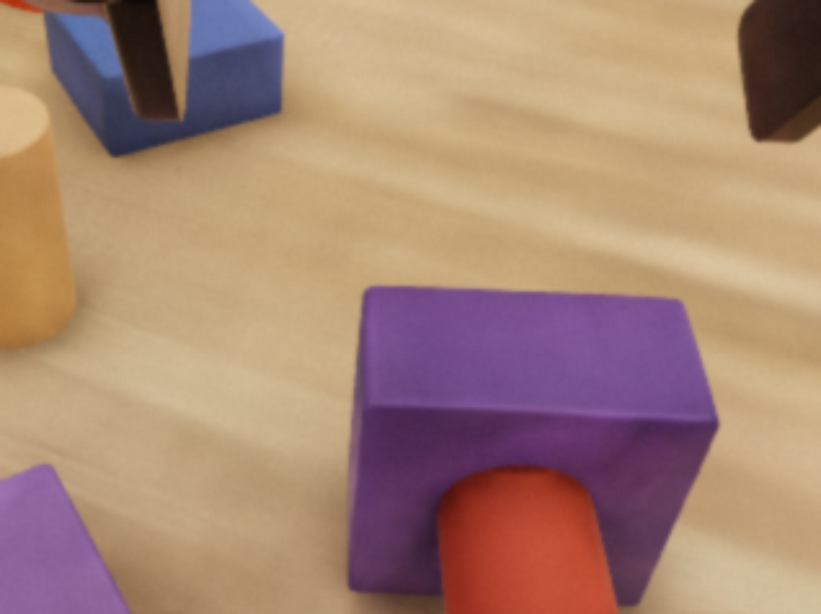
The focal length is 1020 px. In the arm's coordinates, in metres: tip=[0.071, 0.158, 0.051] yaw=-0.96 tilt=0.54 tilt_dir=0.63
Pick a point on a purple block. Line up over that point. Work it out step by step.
Purple block: pixel (561, 383)
Spot straight below the gripper: (404, 397)
Error right in the picture ≈ 0.034 m
Error up in the picture ≈ 0.005 m
Picture right, in the arm's axes = (cos(yaw), sin(yaw)) = (cos(-0.96), sin(-0.96)) = (0.574, -0.819)
Picture up, in the arm's axes = (-sin(yaw), cos(yaw)) = (0.819, 0.574)
Move = error right × picture right + error up × picture up = 0.034 × (0.574, -0.819) + 0.005 × (0.819, 0.574) = (0.024, -0.025) m
New position = tip + move = (0.071, 0.158) + (0.024, -0.025) = (0.095, 0.133) m
Length of the move = √(0.024² + (-0.025)²) = 0.035 m
Lined up before the move (within 0.02 m)? 0.035 ≥ 0.02, so no
